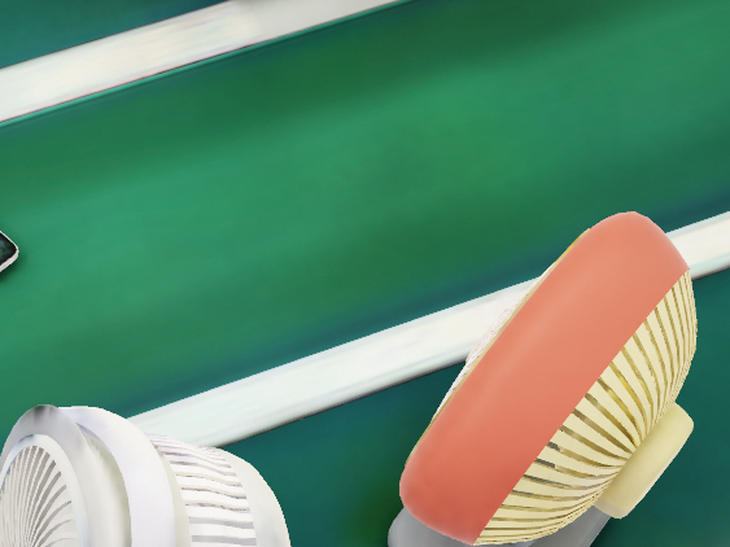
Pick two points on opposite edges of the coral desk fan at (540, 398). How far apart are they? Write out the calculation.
True size ≈ 14.4 cm
Endpoints: (474, 347), (652, 485)
Apparent size = √((652 − 474)² + (485 − 347)²) = 225 px
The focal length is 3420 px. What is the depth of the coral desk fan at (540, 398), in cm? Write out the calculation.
Distance from the camera = focal length × true size ÷ apparent size = 3420 × 14.4 ÷ 225 = 218.9 cm
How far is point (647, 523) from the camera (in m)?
2.348
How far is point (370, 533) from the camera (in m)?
2.315
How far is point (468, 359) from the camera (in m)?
2.231
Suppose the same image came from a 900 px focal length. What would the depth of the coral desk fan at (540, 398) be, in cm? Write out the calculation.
Distance from the camera = focal length × true size ÷ apparent size = 900 × 14.4 ÷ 225 = 57.6 cm
